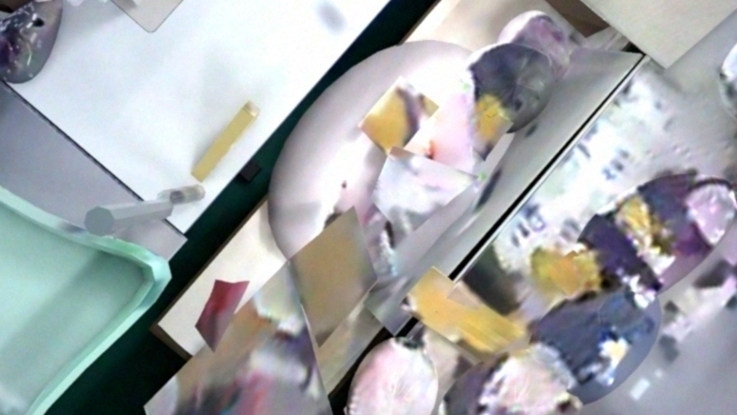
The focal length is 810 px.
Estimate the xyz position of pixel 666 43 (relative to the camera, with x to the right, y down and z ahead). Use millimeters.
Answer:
(483, -267, 1319)

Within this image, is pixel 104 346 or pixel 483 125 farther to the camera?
pixel 483 125

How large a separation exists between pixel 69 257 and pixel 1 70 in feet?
0.96

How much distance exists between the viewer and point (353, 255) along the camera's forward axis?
1307mm

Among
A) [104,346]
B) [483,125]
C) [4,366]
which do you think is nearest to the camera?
[104,346]

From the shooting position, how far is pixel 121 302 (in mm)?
1229

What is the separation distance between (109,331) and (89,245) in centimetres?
13.3

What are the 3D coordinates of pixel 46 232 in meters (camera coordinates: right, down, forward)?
(-0.484, 0.038, 1.214)

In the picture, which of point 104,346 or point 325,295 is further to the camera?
point 325,295

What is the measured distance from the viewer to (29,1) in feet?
3.90

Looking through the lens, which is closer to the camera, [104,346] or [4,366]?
[104,346]

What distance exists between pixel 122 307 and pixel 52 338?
0.366ft

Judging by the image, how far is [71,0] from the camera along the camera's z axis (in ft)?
3.37

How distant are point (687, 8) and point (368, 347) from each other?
79.4 centimetres

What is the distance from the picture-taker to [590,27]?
4.765 feet

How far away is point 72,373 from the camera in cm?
113.6

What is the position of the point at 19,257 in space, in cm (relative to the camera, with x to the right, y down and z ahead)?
(-52.3, 7.5, 121.1)

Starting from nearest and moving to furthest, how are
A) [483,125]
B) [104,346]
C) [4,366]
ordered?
[104,346] < [4,366] < [483,125]

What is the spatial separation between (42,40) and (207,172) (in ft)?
1.01

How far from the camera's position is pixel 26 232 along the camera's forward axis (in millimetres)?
1211

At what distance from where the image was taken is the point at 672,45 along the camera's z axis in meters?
1.32

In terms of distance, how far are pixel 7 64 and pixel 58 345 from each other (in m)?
0.43

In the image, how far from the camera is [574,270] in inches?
52.16
